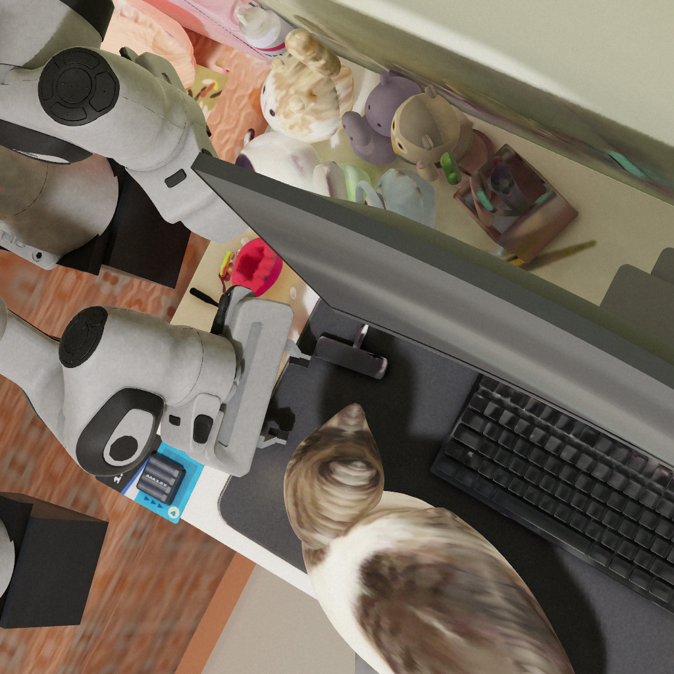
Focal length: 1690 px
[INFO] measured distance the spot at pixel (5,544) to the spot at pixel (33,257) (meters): 0.35
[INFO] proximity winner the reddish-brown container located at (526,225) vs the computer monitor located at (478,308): computer monitor
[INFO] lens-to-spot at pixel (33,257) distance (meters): 2.08
